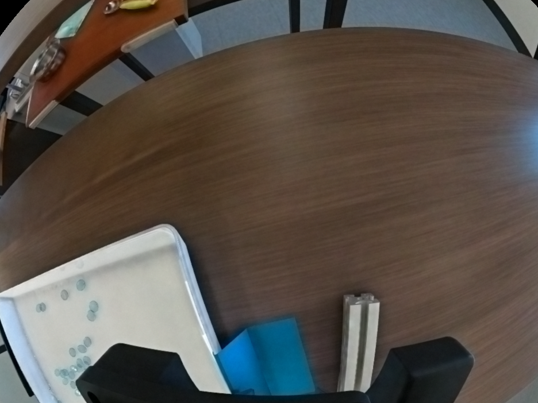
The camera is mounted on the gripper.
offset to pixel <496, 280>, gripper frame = Right: 7.4 in, up: 2.3 in, forward: 1.1 in
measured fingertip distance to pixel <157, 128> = 8.4 in
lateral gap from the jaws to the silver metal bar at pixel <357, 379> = Right: 2.1 in
